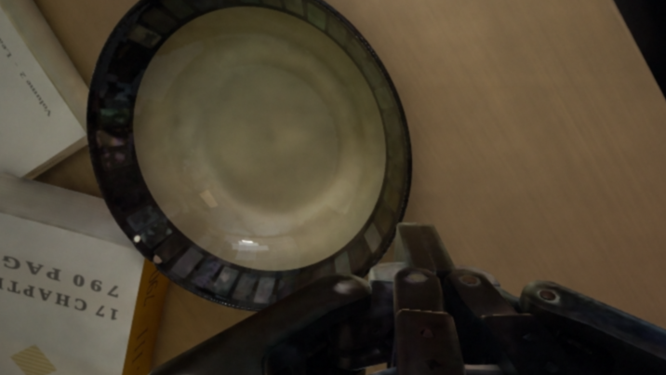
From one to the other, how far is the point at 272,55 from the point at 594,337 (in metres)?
0.247

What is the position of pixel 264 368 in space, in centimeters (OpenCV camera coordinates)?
(-1.3, 3.4, 9.1)

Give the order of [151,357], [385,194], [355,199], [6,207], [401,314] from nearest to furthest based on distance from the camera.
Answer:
[401,314]
[385,194]
[355,199]
[6,207]
[151,357]

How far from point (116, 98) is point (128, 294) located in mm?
143

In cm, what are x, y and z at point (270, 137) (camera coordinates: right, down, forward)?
(-4.2, -3.4, 32.4)

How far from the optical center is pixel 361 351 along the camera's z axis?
122 millimetres

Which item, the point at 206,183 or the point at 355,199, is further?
the point at 206,183

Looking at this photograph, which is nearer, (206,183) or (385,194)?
(385,194)

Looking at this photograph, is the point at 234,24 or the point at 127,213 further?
the point at 127,213

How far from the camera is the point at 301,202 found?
0.330 metres

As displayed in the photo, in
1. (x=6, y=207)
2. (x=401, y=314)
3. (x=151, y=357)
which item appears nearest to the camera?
(x=401, y=314)

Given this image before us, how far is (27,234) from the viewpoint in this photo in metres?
0.330

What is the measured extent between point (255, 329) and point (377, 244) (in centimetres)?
18.3

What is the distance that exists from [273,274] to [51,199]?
6.94 inches

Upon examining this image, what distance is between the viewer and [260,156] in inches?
12.98

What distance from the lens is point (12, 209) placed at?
330mm

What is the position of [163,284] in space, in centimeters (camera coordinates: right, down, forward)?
(-13.7, 7.8, 38.6)

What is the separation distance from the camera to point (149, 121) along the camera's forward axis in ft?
1.045

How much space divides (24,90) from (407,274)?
1.074 ft

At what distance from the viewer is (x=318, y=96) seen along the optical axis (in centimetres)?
30.5

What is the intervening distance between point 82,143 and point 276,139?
153mm

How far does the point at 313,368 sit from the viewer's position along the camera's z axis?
0.400 feet

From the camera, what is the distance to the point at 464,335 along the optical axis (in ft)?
0.366
